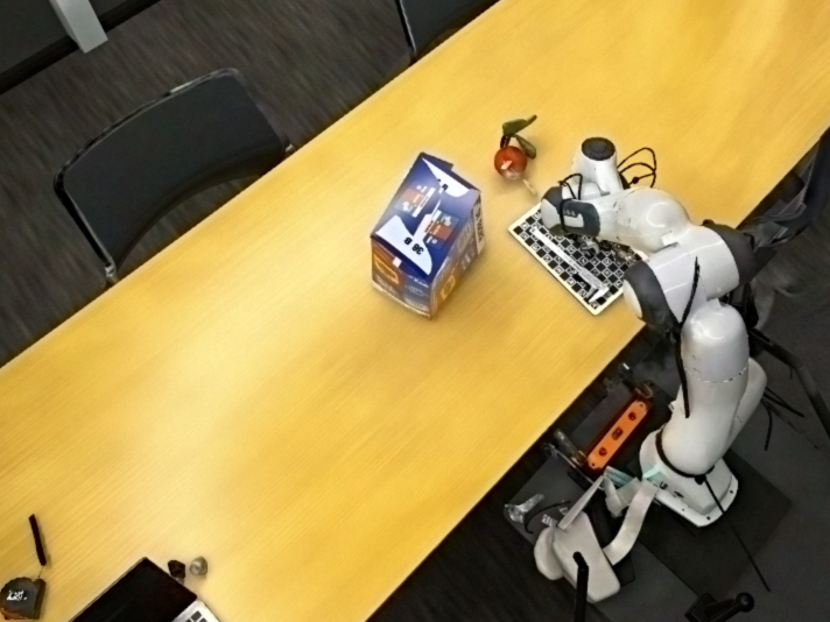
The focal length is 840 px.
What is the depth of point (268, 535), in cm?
165.2
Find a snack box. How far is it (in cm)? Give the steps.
Location: (435, 197)
Endpoints: (392, 298), (463, 178)
Size in the image = sqrt((463 - 392)^2 + (298 - 178)^2) = 139 px
Physical size ≈ 30.5 cm
Distance from the camera = focal length * physical size / size in the image = 840 * 30.5 / 139 = 184.3 cm
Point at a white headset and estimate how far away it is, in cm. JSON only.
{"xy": [613, 546], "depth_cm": 172.1}
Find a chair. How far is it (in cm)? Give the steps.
Location: (219, 138)
Endpoints: (79, 229), (259, 96)
Size in the image = sqrt((259 - 79)^2 + (229 - 96)^2) = 224 px
Physical size ≈ 49.2 cm
Distance from the camera = focal length * physical size / size in the image = 840 * 49.2 / 224 = 184.5 cm
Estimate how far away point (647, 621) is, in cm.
175.0
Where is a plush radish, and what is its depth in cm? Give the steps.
Location: (506, 161)
Endpoints: (514, 180), (516, 118)
Size in the image = sqrt((516 - 514)^2 + (180 - 118)^2) = 62 px
Physical size ≈ 14.9 cm
Distance from the camera = focal length * physical size / size in the image = 840 * 14.9 / 62 = 201.9 cm
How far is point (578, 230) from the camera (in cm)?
154.6
